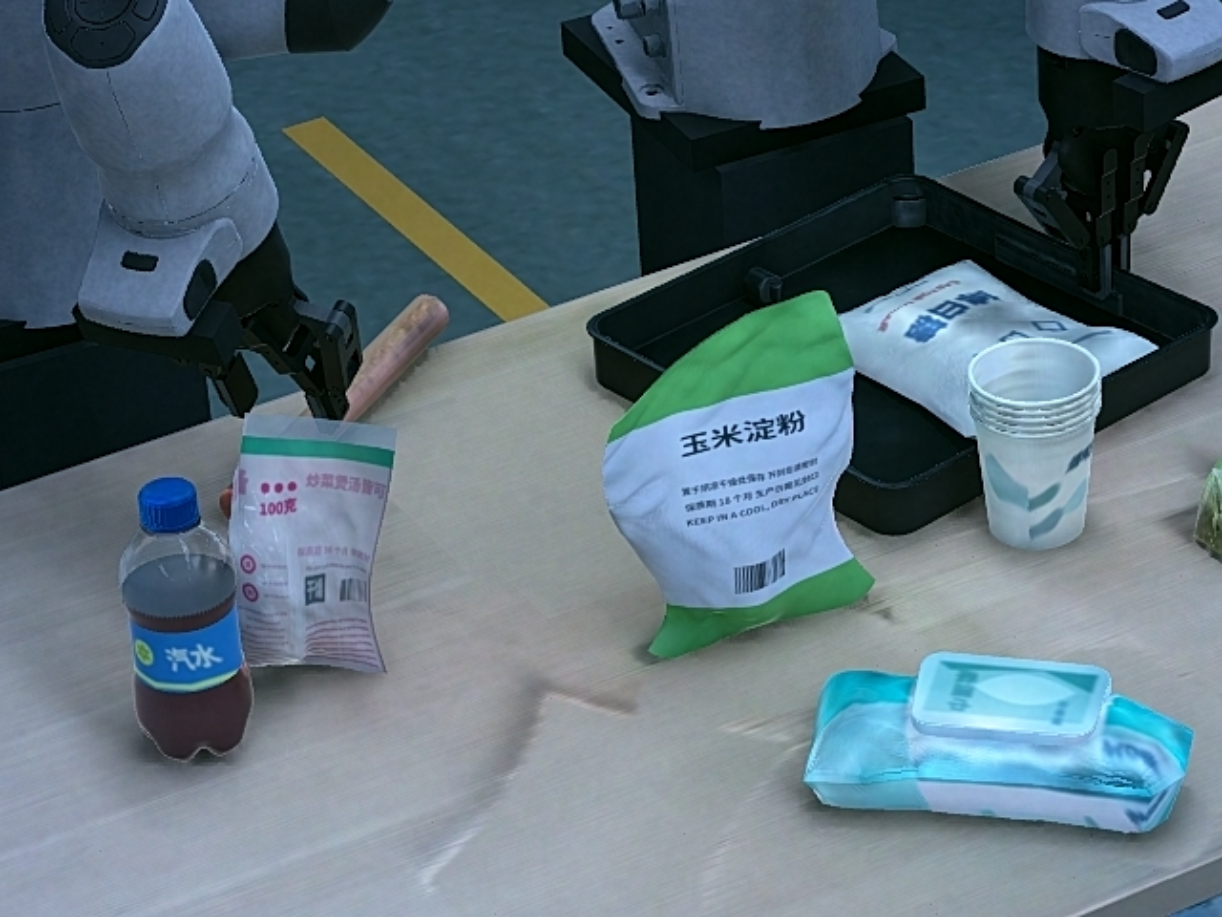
Prompt: Does the cola bottle seen at (186,618) measure less than 0.23 feet from side to side?
Response: yep

Prompt: From where this photo was taken, how far away is the teal wet wipes pack seen at (963,730)? Round it.
Response: 8 feet

